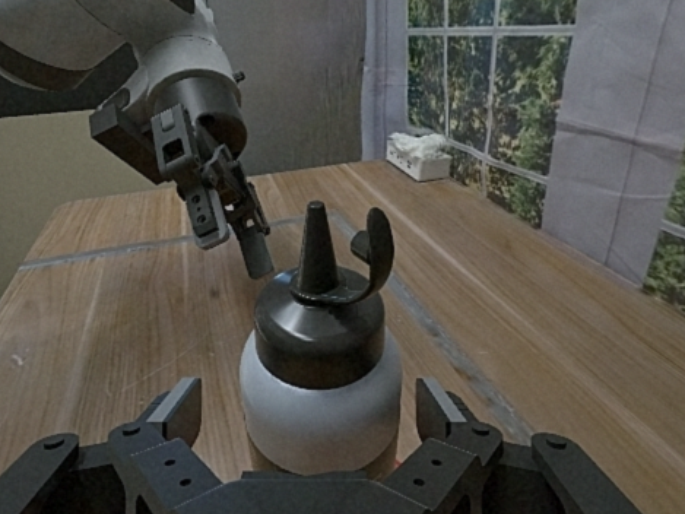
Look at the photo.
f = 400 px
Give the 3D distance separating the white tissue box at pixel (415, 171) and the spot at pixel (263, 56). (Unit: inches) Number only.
52.9
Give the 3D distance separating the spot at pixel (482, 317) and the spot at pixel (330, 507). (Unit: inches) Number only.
15.8
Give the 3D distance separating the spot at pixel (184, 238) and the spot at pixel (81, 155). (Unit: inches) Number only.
56.4
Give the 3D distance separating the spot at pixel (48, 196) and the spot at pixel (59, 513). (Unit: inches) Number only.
79.2
